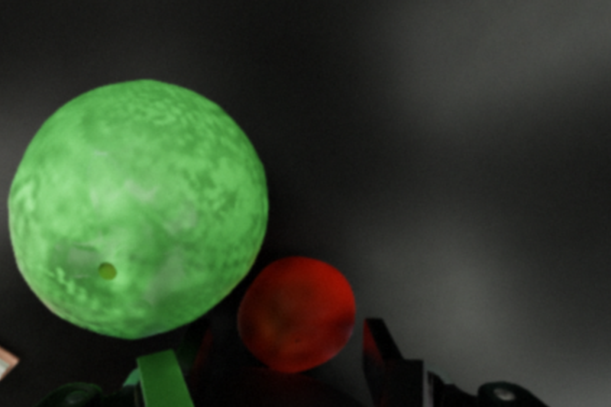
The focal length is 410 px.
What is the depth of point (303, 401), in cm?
15.4
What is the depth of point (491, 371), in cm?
20.4
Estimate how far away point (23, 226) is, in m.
0.10
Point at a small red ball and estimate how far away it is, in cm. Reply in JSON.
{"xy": [319, 317], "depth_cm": 14.9}
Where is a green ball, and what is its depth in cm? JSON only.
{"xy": [181, 203], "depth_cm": 9.9}
